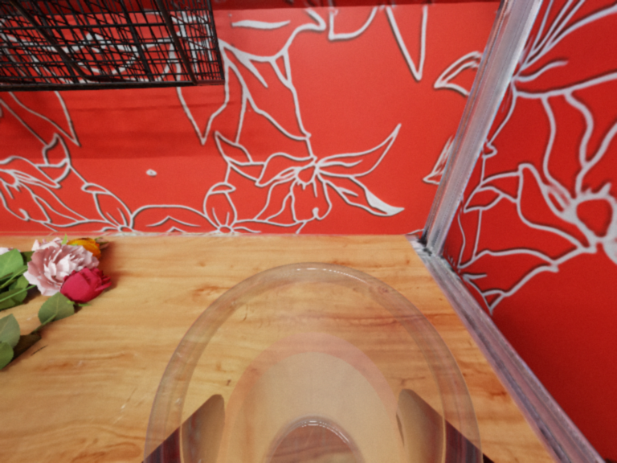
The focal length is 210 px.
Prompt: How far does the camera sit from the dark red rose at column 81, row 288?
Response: 298 millimetres

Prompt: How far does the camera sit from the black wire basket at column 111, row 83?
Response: 211 millimetres

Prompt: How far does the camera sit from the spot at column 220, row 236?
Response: 454 millimetres

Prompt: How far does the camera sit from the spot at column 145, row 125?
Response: 365 millimetres

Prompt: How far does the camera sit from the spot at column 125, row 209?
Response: 452 millimetres

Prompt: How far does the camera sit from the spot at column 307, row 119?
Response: 354 millimetres

